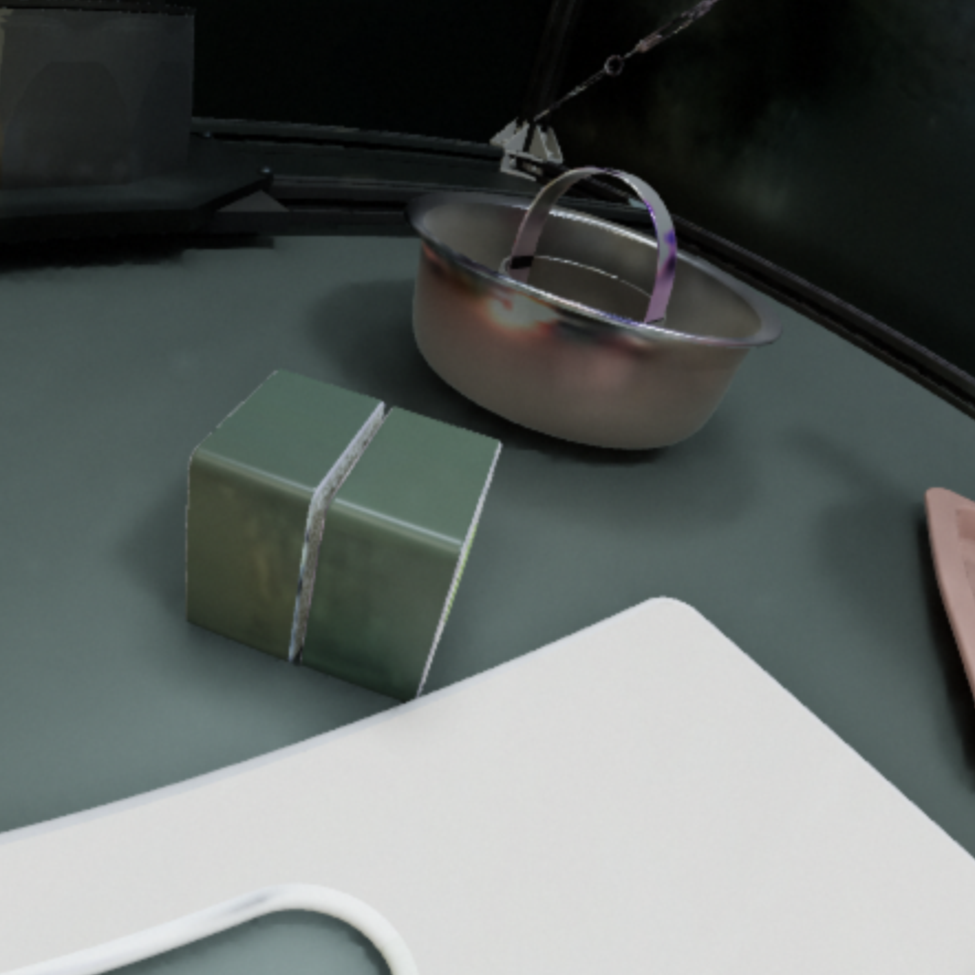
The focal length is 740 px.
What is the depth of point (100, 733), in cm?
9.9
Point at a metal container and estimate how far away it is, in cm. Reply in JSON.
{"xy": [601, 356], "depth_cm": 18.3}
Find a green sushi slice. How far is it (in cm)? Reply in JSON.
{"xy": [358, 616], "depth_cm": 11.2}
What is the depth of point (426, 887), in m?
0.088
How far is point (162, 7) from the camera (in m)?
0.241
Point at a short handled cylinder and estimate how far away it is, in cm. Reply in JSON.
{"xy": [572, 276], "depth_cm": 25.6}
